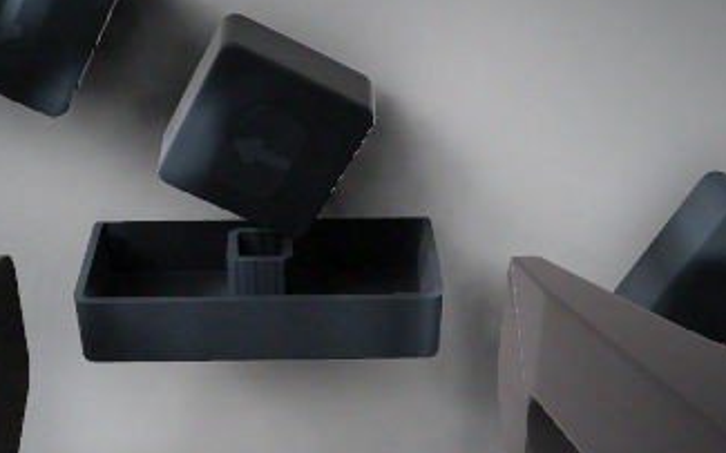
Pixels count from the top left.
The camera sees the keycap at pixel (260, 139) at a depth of 4.3 inches.
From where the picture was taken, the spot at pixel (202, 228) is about 4.9 inches away.
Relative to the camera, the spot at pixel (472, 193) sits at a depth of 4.9 inches.
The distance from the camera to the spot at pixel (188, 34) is 4.5 inches.
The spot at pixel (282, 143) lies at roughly 4.3 inches from the camera.
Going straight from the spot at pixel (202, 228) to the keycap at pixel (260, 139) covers 0.7 inches.
